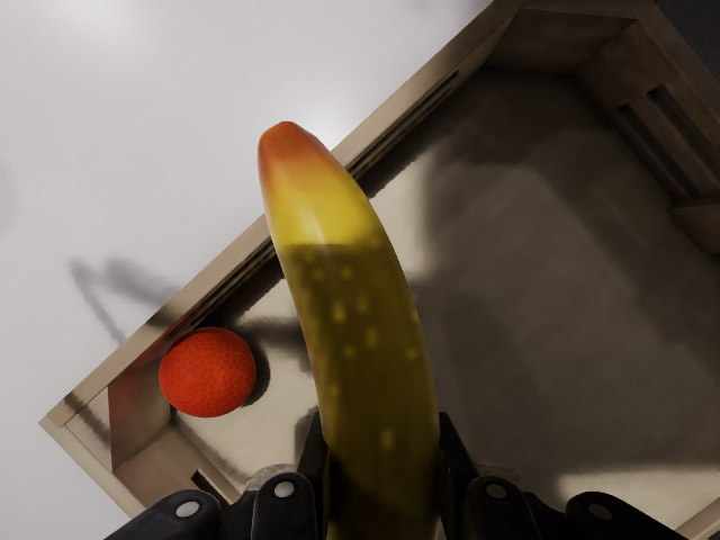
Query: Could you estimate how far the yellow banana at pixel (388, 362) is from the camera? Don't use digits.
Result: ninety-three millimetres
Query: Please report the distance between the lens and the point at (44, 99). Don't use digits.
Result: two hundred one millimetres
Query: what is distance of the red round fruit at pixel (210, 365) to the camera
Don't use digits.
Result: one hundred sixty-six millimetres
